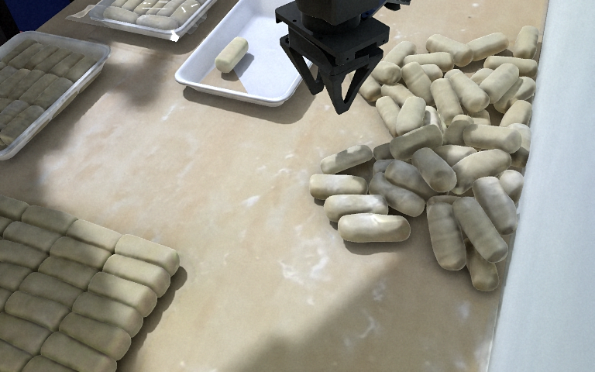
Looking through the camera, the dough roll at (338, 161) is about 59.0 centimeters away.
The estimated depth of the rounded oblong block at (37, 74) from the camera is 71.7 centimeters.
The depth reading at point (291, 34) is 51.4 centimeters.
